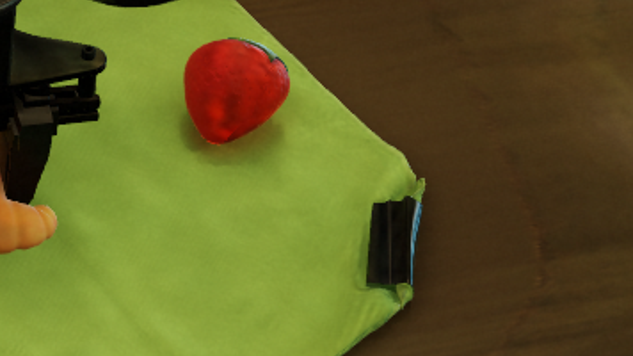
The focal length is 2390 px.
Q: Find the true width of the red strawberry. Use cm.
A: 4.5 cm.
